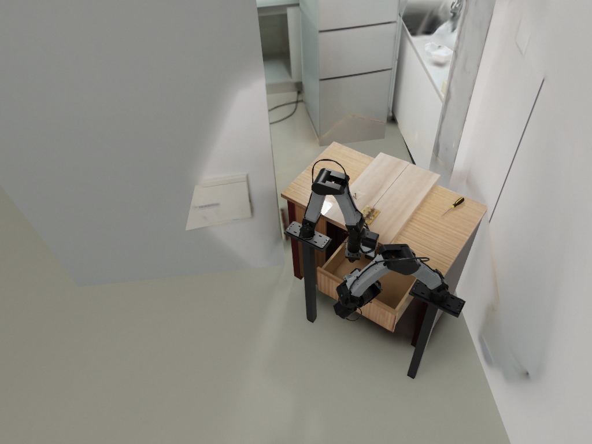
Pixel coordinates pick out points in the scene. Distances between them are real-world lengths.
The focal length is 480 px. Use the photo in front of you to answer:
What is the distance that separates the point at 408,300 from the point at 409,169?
0.699 meters

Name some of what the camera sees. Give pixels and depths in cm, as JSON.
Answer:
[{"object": "wooden board", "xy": [373, 185], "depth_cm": 235.4}]

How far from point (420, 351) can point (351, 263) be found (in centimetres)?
52.4

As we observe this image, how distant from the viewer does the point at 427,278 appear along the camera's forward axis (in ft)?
5.742

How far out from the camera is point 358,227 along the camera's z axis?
1.937m

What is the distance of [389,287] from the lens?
2203mm

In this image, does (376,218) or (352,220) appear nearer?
(352,220)

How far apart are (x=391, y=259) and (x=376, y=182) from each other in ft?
2.783

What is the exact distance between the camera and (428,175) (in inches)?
93.70

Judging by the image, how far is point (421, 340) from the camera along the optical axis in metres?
2.189

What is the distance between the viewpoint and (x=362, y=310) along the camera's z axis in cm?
210.8

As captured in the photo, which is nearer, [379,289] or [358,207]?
[379,289]

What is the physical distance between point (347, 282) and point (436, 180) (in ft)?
3.021

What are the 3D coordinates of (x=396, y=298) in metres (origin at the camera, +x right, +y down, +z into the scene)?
(0.458, 0.345, 2.165)

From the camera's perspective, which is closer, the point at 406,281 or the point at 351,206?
the point at 351,206

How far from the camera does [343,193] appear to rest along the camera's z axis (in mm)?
1829

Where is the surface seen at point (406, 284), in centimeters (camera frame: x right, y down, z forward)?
(51.2, 29.0, 220.8)

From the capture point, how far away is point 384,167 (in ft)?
7.984
